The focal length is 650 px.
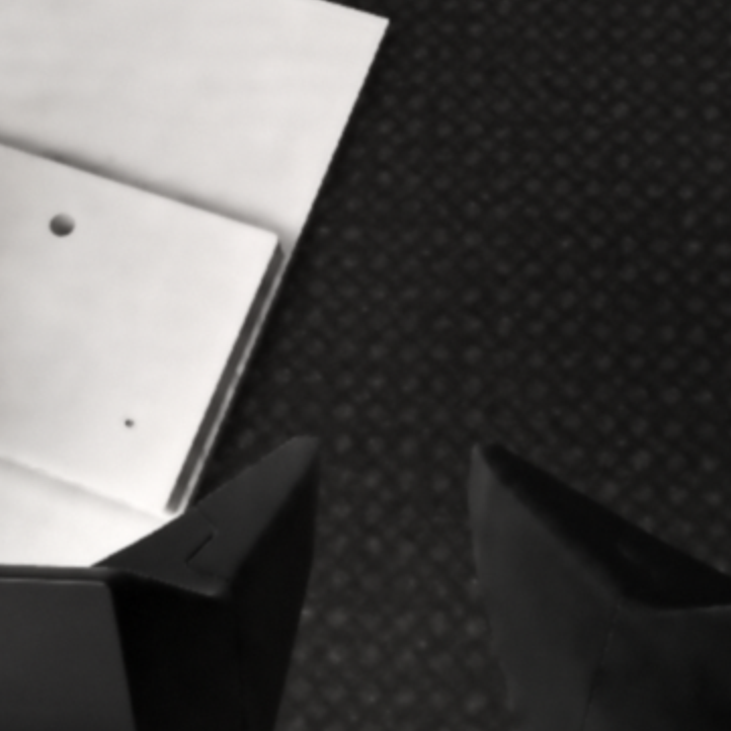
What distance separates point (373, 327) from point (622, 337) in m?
0.092

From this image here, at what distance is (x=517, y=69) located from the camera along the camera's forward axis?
28.6cm

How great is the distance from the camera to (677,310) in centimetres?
25.1

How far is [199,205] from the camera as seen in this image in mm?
254

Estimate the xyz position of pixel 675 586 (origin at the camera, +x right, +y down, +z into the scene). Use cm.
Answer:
(2.9, 2.1, 6.0)

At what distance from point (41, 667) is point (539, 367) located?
222 millimetres

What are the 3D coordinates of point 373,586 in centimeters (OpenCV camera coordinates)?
(0.3, 7.6, 21.3)

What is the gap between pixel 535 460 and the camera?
0.230 meters

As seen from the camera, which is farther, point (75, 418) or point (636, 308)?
point (636, 308)

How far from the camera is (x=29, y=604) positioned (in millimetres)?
34

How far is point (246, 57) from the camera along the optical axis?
0.277m

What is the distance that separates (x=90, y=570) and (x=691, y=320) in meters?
0.255

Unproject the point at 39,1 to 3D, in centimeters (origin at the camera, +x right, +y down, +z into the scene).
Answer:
(-13.5, -14.8, 28.5)

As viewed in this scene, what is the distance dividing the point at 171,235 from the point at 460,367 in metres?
0.114

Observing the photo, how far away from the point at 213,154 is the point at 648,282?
173 millimetres

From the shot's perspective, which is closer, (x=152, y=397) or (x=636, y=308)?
(x=152, y=397)

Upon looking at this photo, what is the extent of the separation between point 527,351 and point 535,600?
0.175 meters

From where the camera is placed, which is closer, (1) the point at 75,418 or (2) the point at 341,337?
(1) the point at 75,418

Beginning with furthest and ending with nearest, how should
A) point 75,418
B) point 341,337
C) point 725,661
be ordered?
point 341,337, point 75,418, point 725,661

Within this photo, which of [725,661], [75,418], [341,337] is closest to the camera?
[725,661]

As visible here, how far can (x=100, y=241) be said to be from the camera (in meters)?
0.233

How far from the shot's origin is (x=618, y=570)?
6.3 cm

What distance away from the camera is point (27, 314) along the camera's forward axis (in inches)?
8.76
